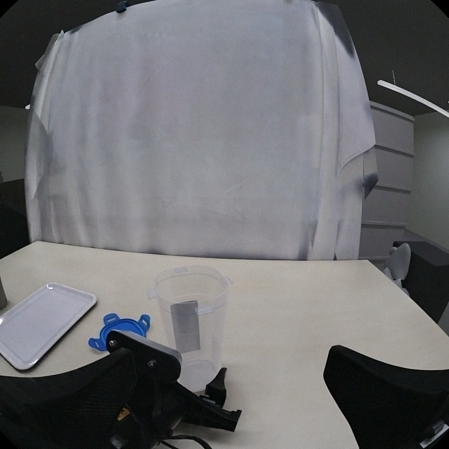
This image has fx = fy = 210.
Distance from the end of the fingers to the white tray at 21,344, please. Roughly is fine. 42 centimeters
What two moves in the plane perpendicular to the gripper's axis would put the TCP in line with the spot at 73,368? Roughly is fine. left: 24 centimeters, then down: 15 centimeters
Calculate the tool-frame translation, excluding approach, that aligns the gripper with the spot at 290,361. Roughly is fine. right: 10 centimeters, then down: 14 centimeters
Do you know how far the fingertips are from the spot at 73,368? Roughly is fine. 31 centimeters
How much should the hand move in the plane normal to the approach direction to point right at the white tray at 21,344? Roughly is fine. left: 38 centimeters, then down: 15 centimeters
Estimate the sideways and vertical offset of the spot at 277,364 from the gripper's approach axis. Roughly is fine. right: 8 centimeters, then down: 14 centimeters
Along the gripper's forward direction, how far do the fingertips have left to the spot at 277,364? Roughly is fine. 18 centimeters
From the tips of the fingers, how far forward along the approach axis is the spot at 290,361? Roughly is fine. 19 centimeters
